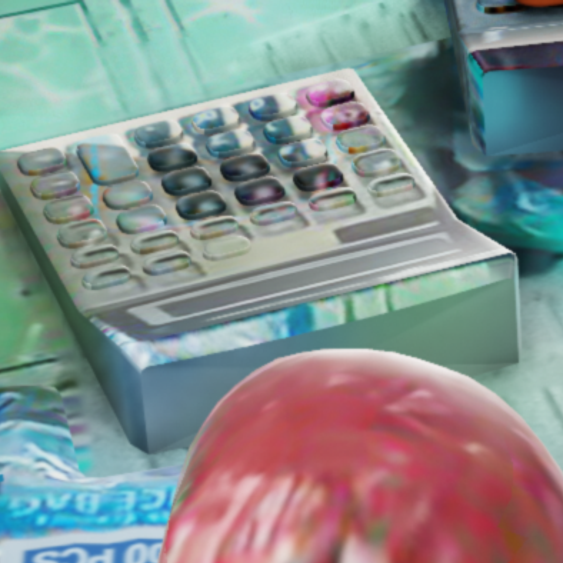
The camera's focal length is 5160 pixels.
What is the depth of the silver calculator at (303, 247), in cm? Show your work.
Physical size ~ 14.0 cm
Edge pixels: (60, 307), (451, 211)
Apparent size = sqrt((451 - 60)**2 + (307 - 211)**2) = 403 px
Depth = focal length * physical size / apparent size = 5160 * 14.0 / 403 = 179.3 cm
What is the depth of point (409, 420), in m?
1.529
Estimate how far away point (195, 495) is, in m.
1.538
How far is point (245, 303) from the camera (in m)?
1.714
